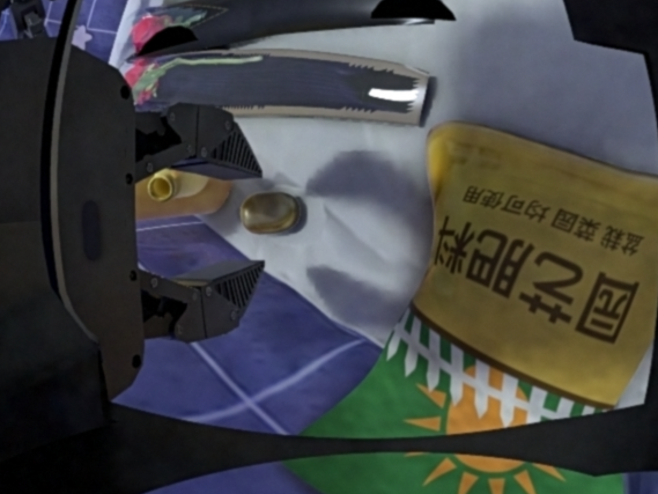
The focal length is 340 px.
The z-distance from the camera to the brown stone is 239 mm.
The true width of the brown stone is 31 mm.
